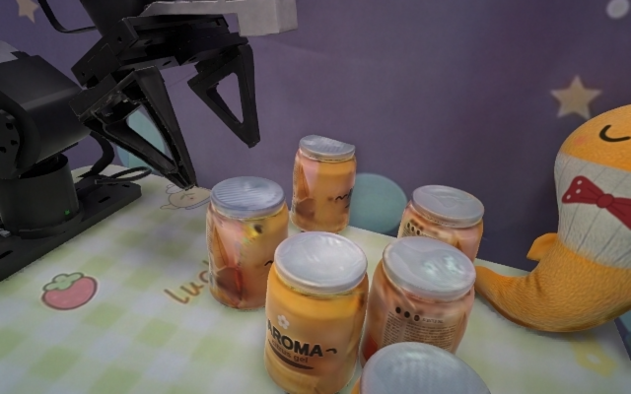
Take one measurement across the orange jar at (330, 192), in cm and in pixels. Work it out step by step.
Physical span ≈ 6.1 cm
Endpoints: (293, 189), (351, 195)
Apparent span = √((351 - 293)² + (195 - 189)²) = 58 px
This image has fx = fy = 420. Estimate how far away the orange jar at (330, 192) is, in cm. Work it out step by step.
Depth = focal length · physical span / apparent span = 420 · 6.1 / 58 = 44.2 cm
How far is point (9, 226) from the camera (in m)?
0.372
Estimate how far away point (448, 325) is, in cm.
24.3
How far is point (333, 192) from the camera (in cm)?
41.3
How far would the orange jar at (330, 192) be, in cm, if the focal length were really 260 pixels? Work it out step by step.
Depth = focal length · physical span / apparent span = 260 · 6.1 / 58 = 27.3 cm
